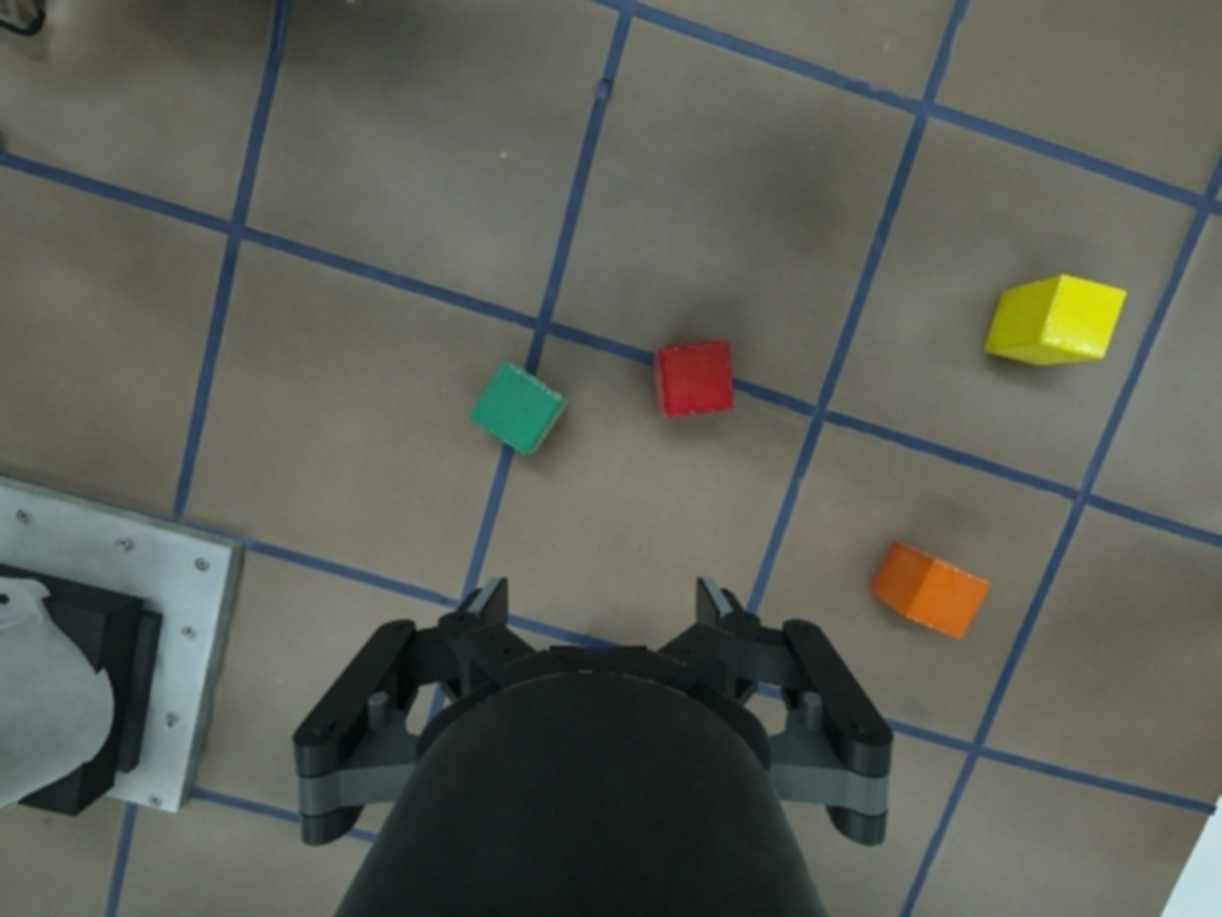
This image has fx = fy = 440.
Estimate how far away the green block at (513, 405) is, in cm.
31.7
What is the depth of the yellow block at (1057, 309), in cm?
33.0
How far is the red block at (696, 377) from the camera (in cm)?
31.8
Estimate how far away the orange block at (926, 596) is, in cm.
33.3
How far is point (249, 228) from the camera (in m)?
0.345
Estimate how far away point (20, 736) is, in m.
0.293
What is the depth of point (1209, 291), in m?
0.359
